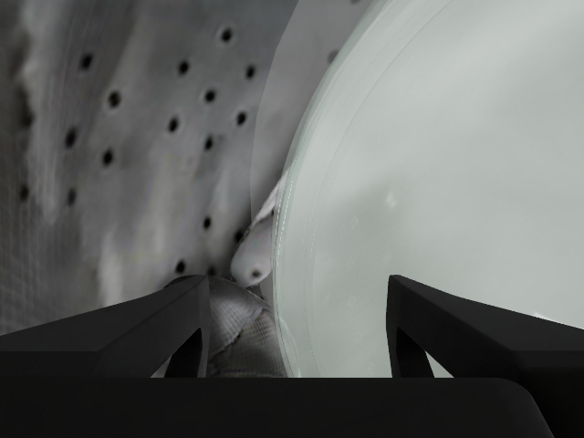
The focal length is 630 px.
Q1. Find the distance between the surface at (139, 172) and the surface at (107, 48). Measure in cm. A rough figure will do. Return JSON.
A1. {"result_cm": 4}

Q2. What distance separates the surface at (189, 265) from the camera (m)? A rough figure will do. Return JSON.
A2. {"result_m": 0.18}

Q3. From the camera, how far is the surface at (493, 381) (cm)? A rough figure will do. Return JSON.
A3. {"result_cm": 7}

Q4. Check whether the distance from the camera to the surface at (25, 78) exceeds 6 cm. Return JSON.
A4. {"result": true}

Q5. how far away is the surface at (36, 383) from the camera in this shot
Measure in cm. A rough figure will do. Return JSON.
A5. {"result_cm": 7}

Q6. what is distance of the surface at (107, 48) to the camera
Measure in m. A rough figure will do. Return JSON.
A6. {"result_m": 0.13}

